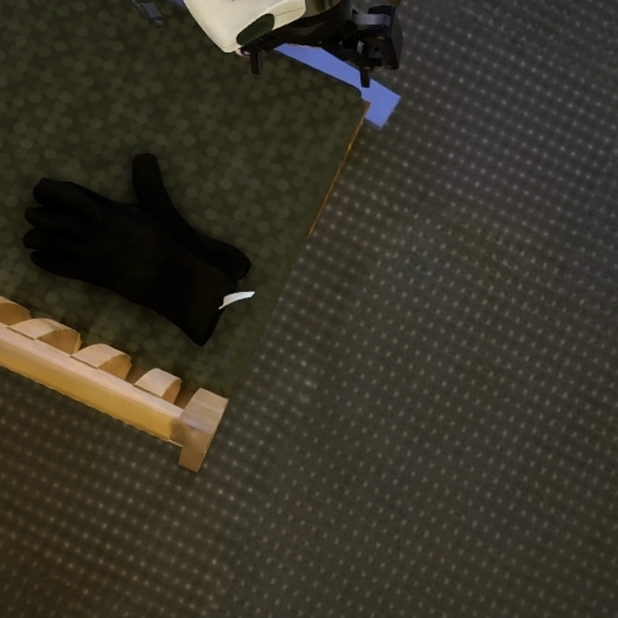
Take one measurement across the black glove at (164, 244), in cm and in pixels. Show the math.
True span: about 24.5 cm
Edge pixels: (39, 183), (238, 280)
Span in the image = sqrt((238 - 39)^2 + (280 - 183)^2) = 221 px
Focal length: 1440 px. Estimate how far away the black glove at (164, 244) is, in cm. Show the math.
Distance = focal length * true span / span in the image = 1440 * 24.5 / 221 = 159.6 cm
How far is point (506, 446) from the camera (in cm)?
233.8
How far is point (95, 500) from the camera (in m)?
2.280
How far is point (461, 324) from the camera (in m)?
2.367
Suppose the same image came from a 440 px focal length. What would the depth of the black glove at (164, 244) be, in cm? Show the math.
Distance = focal length * true span / span in the image = 440 * 24.5 / 221 = 48.8 cm
